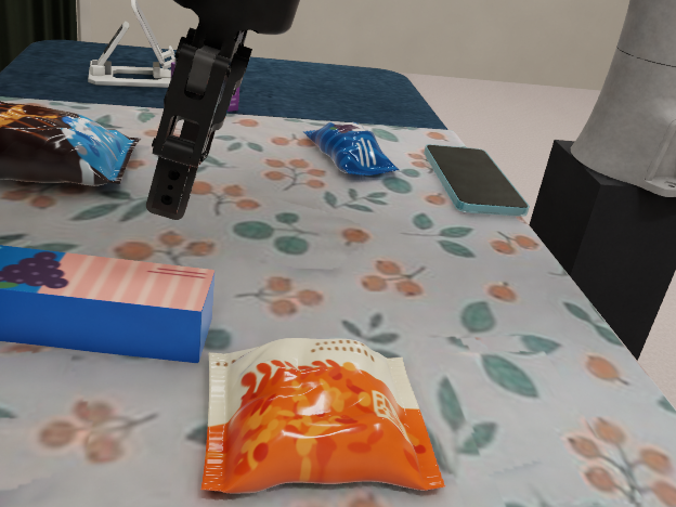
In this image, the depth of the white phone stand located at (102, 67) is roughly 846 millimetres.
The offset in depth of the surface at (115, 100) relative to the surface at (134, 489) is 460 millimetres.
The range from the camera to the blue small snack packet located at (352, 159) is 690 millimetres.
Looking at the surface at (629, 144) and the surface at (224, 267), the camera sits closer to the surface at (224, 267).
From the camera's viewpoint, the farther of the surface at (456, 246) and the black smartphone located at (467, 177) is the black smartphone located at (467, 177).
